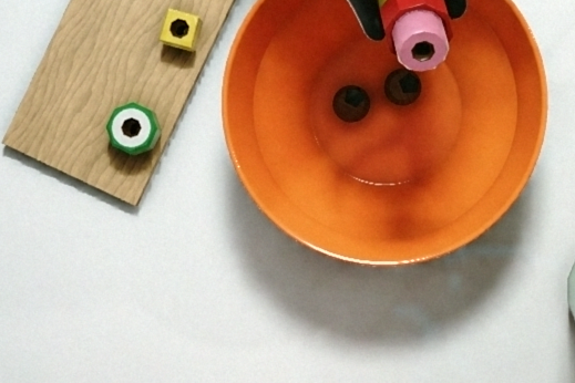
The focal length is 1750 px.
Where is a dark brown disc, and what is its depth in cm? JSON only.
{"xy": [398, 90], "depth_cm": 87.9}
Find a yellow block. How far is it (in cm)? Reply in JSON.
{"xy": [177, 19], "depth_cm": 87.4}
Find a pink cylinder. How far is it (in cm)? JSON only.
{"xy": [428, 44], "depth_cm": 74.4}
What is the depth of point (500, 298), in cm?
87.8
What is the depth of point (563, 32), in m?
0.891
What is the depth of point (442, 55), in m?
0.740
